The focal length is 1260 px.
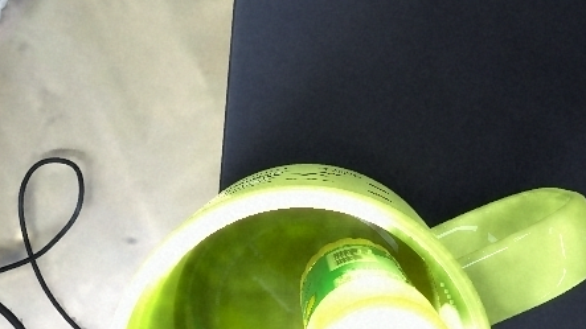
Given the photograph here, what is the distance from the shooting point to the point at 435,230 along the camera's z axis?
13.77 inches

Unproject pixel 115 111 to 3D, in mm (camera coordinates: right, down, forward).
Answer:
(-156, -46, 1107)

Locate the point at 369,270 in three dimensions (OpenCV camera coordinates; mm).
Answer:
(18, 24, 291)

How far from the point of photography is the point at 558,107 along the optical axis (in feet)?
1.196

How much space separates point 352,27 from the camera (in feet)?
1.197

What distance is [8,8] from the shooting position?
1105mm

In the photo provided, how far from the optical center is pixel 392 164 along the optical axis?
0.367m

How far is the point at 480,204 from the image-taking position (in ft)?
1.204

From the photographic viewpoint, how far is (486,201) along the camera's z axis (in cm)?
36.7

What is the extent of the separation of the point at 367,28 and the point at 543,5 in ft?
0.168

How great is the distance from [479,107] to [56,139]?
0.790 metres

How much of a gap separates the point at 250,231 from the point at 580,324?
0.329 feet

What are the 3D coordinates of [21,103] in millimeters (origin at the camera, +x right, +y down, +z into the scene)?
(-238, -54, 1110)

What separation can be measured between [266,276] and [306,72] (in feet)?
0.198

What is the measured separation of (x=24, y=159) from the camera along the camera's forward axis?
3.651ft

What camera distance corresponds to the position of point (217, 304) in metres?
0.363

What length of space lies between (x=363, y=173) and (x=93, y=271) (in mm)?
780
